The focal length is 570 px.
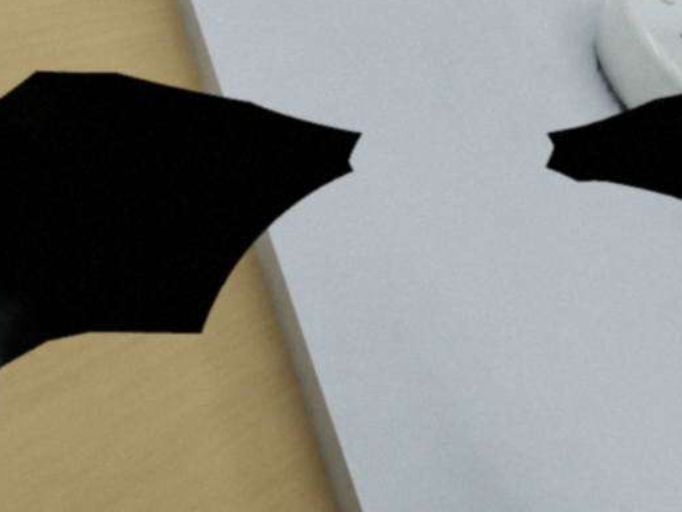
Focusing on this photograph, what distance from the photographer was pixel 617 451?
0.148 metres

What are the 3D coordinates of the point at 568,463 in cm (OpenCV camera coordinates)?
(6.3, 5.7, 14.3)

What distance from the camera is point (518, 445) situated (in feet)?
0.471

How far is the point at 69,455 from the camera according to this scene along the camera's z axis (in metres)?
0.144

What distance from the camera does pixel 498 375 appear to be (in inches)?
6.11

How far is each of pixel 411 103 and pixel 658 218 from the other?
105 millimetres

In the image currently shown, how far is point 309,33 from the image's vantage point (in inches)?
8.64

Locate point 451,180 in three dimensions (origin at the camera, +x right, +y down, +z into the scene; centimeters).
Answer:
(3.9, -2.5, 19.5)

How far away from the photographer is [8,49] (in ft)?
0.694

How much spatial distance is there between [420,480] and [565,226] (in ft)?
0.360

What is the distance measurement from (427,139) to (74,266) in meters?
0.194

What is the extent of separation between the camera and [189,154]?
0.019m

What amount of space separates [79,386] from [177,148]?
0.497 feet

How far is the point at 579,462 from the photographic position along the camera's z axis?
0.472 feet

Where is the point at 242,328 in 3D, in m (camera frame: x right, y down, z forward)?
(-0.027, 0.022, 0.172)

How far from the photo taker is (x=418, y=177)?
0.632 ft

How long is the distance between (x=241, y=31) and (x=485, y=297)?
0.119 meters

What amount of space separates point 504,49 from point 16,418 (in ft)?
0.704
